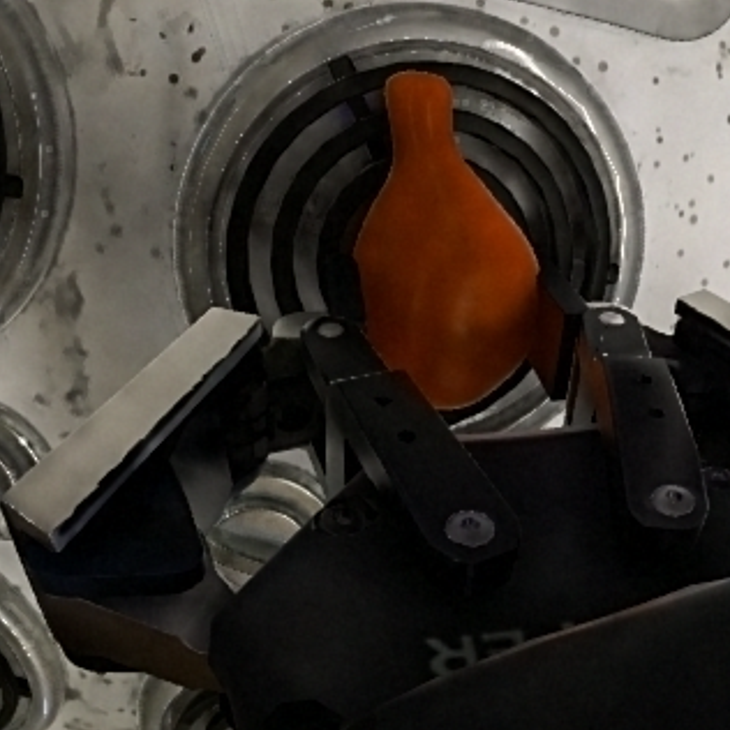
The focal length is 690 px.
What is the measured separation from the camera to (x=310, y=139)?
0.559 ft

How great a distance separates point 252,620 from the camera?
0.237 ft

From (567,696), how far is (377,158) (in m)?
0.148

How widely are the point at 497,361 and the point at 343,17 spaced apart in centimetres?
9.4

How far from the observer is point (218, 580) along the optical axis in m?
0.082

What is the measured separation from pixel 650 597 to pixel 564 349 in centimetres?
7.4

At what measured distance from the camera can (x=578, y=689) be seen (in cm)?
4.0

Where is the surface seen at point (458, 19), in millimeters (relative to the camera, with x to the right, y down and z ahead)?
(25, -86, 157)

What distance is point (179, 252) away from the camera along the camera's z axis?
17.7 cm

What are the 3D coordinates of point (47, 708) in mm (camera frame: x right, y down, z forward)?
(-124, 148, 241)

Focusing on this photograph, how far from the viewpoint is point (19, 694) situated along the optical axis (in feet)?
0.774

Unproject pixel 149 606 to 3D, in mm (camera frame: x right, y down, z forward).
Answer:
(-25, 30, 78)

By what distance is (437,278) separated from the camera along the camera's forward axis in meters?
0.144

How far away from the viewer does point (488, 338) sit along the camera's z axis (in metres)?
0.148

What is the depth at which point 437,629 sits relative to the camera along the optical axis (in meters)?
0.072

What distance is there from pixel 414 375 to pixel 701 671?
118 millimetres

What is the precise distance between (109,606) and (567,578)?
5.3 centimetres

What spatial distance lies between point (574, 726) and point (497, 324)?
0.116m
